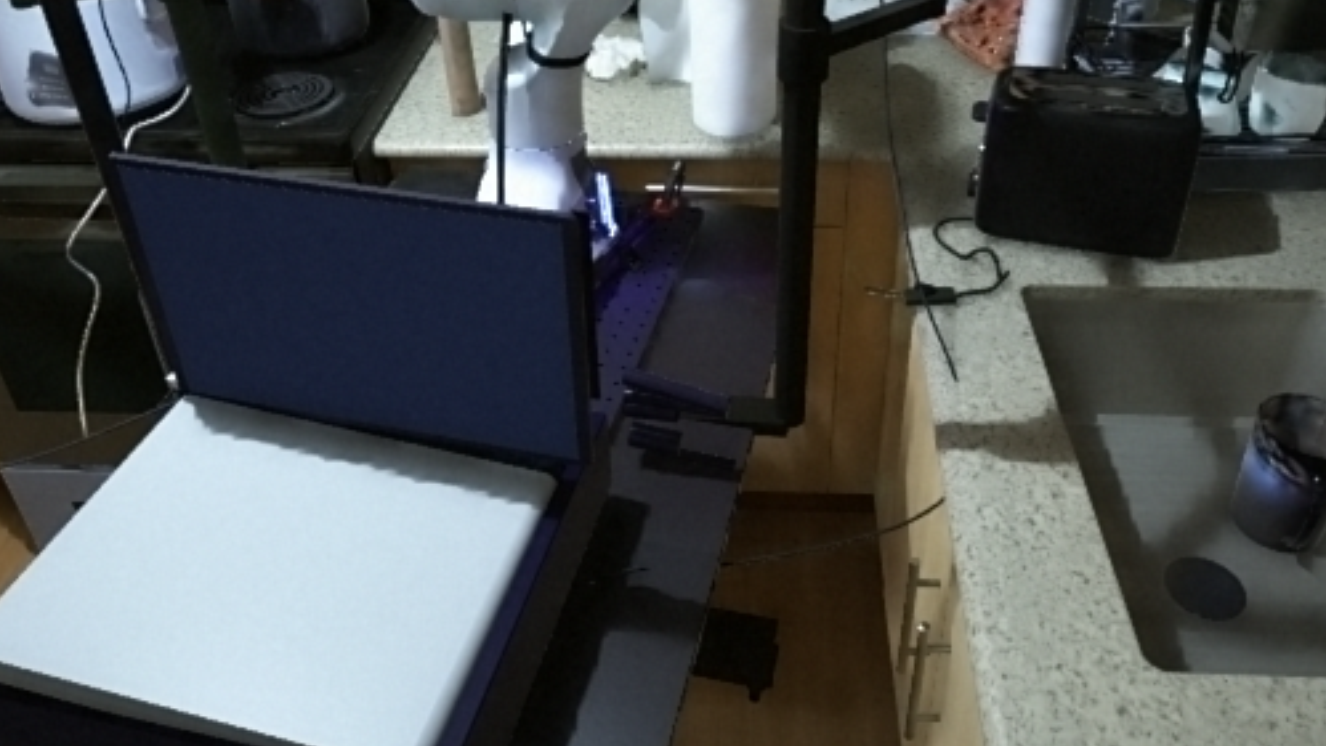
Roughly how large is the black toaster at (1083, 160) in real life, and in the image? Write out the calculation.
Actual span ≈ 24.6 cm
Opposite edges: (980, 149), (1195, 172)
Apparent span = √((1195 - 980)² + (172 - 149)²) = 216 px
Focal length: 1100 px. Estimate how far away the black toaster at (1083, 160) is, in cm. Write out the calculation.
Distance = focal length · actual span / apparent span = 1100 · 24.6 / 216 = 125.3 cm
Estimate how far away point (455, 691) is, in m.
0.766
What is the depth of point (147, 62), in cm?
161.0
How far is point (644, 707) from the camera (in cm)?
87.4
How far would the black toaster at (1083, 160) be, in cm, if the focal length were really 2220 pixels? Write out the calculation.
Distance = focal length · actual span / apparent span = 2220 · 24.6 / 216 = 252.8 cm
